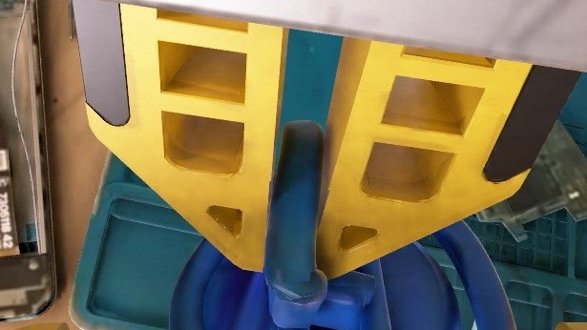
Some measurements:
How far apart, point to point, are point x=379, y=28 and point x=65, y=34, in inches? 11 inches
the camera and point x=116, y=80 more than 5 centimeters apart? yes
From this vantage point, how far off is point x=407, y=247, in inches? 6 inches
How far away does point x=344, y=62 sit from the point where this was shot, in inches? 5 inches
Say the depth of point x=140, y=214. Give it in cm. 26 centimeters
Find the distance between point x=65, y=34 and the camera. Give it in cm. 28 centimeters
